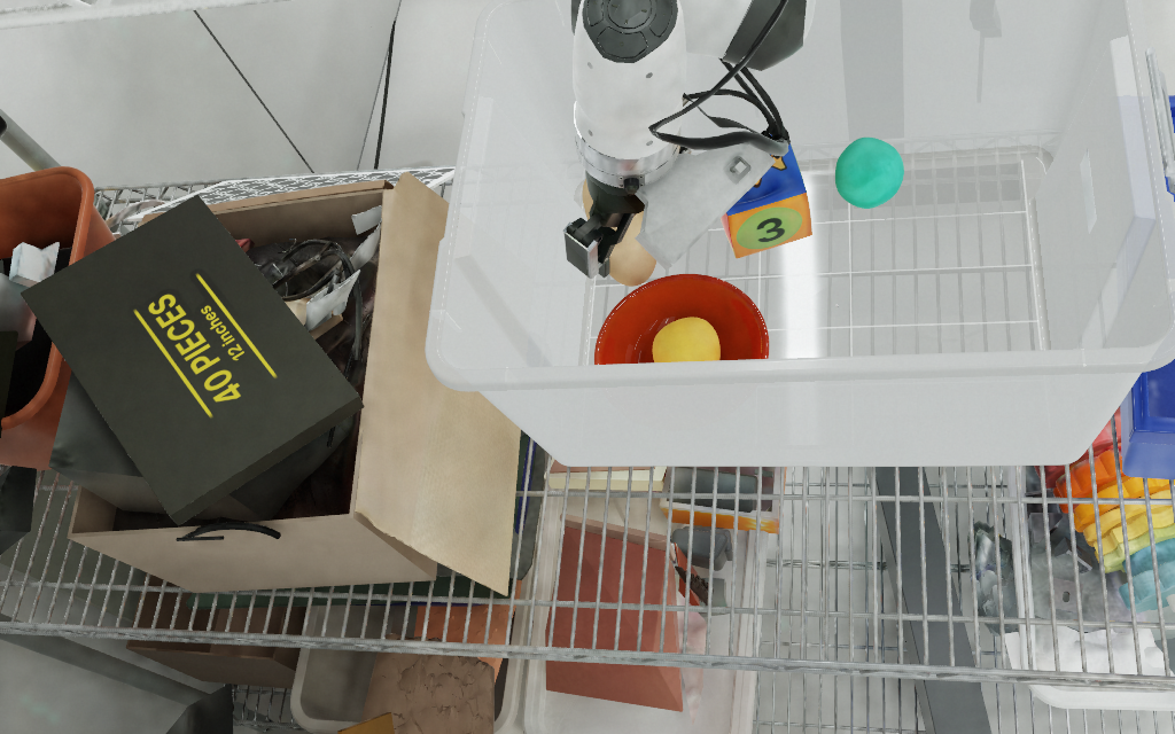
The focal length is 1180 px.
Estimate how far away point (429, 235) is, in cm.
107.9
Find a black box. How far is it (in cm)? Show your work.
Location: (214, 375)
Edges: (99, 412), (277, 293)
Apparent size = √((277 - 99)² + (412 - 293)²) = 214 px
Real size ≈ 16.6 cm
Depth = focal length · real size / apparent size = 1180 · 16.6 / 214 = 91.5 cm
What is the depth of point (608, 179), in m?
0.975
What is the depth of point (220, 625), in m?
1.772
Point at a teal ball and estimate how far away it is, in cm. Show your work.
Location: (871, 170)
Edges: (869, 137), (869, 208)
Apparent size = 208 - 137 = 71 px
Real size ≈ 6.7 cm
Depth = focal length · real size / apparent size = 1180 · 6.7 / 71 = 111.4 cm
